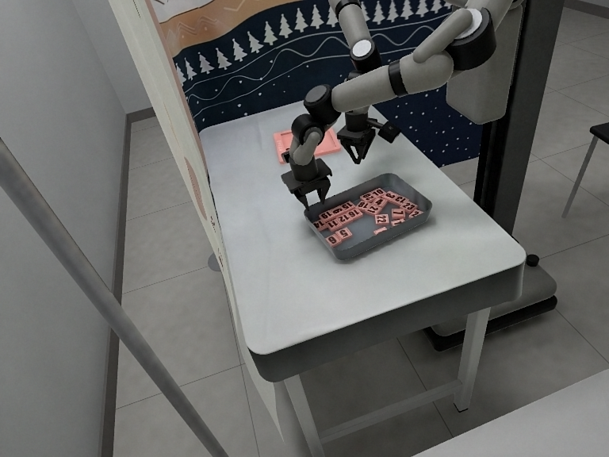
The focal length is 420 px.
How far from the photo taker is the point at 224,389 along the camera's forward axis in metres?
1.56

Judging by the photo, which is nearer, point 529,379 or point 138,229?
point 529,379

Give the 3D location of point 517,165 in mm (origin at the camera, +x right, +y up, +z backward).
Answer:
(657, 195, -1294)

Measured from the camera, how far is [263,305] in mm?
873

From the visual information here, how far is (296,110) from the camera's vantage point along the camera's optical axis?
1524 mm

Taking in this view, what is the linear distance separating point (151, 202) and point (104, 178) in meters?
0.31

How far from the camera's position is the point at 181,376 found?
5.347 ft

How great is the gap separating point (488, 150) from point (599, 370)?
83.4 cm

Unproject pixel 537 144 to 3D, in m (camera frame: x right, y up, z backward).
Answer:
(1.328, 0.482, -2.391)

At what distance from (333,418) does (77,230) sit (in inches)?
50.46

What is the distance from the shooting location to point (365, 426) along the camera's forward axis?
1236 millimetres

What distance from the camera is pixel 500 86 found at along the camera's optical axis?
1056 mm

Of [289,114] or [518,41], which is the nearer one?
[518,41]

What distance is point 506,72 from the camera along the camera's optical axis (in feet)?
3.40

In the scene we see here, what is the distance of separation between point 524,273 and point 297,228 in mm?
938

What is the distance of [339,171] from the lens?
46.96 inches

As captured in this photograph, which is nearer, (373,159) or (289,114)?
(373,159)

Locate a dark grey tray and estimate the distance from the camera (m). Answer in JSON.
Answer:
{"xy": [390, 182], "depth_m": 1.089}
